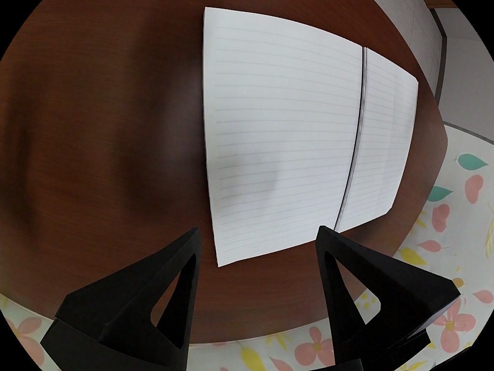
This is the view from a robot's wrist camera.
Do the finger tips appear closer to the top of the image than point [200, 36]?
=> no
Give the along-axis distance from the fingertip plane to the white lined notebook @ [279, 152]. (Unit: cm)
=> 6.0
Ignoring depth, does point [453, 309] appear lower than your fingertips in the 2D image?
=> yes
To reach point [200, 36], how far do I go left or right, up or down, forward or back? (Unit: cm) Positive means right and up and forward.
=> (-3.8, 11.5, 5.2)
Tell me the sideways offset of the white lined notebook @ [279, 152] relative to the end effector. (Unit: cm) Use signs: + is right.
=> 1.7
